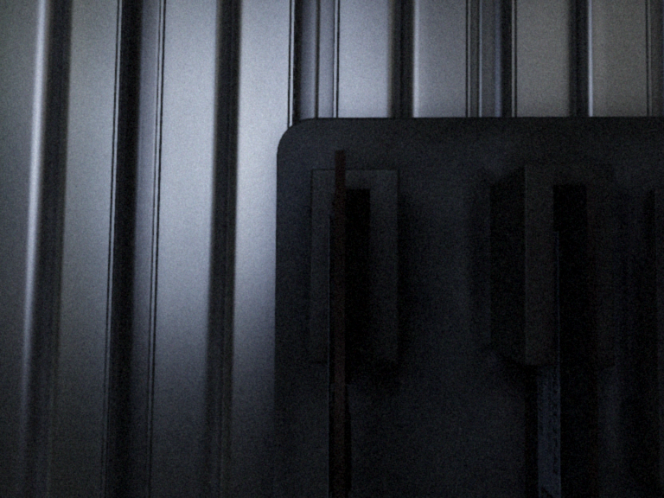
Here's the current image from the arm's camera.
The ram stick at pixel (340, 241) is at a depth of 7.2 cm.
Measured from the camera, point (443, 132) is 11.9 cm away.
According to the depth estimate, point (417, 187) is 11.9 cm from the camera.
